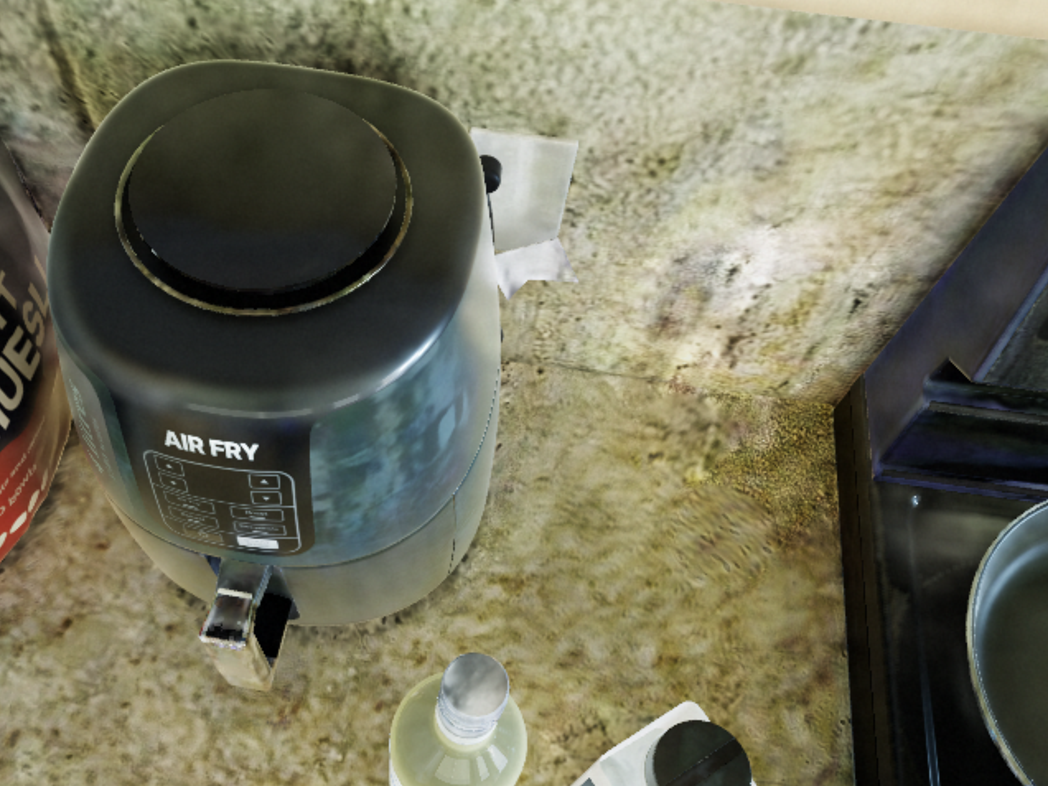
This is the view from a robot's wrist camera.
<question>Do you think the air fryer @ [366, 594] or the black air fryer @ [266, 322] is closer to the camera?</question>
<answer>The black air fryer.</answer>
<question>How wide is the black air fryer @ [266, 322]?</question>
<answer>About 24.9 centimeters.</answer>
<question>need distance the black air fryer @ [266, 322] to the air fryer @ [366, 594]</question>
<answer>About 23.8 centimeters.</answer>
